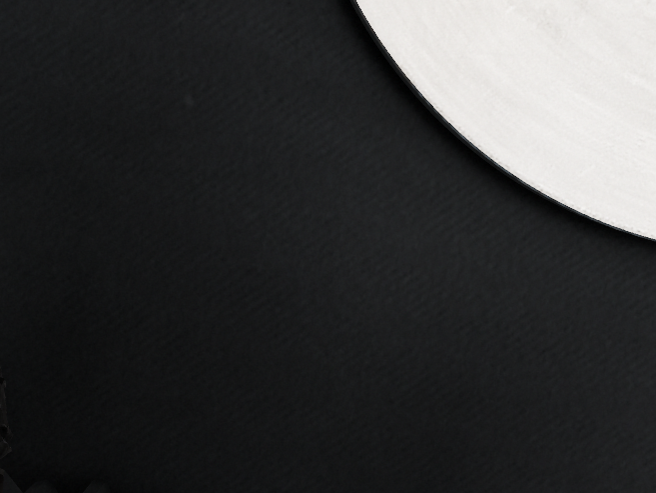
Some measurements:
**Question:** Tell me the distance from the camera to the point at (540, 472). Use centimeters. A rough figure will do. Answer in JSON.
**Answer:** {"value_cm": 18}

**Question:** Tell me the distance from the camera to the point at (375, 316). Use centimeters. A rough figure will do. Answer in JSON.
**Answer:** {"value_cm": 17}

**Question:** Tell me the distance from the camera to the point at (528, 299). Use centimeters. A rough figure will do. Answer in JSON.
**Answer:** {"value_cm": 17}

**Question:** Tell me the distance from the camera to the point at (513, 484). Use centimeters. A rough figure will do. Answer in JSON.
**Answer:** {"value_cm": 18}

